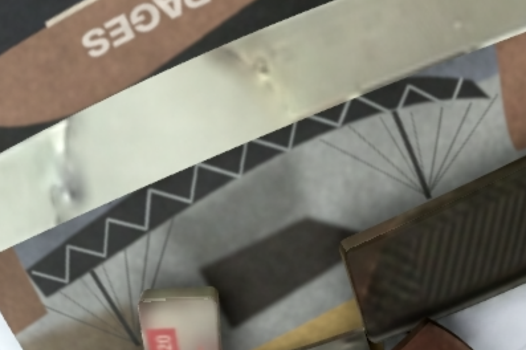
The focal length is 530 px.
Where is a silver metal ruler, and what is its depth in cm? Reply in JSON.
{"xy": [56, 161], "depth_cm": 13.0}
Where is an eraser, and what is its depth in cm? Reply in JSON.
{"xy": [192, 313], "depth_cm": 13.3}
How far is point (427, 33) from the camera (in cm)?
12.1
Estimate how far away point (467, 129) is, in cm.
12.9
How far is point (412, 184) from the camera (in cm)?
13.3
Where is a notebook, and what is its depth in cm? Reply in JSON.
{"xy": [65, 21], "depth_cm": 12.2}
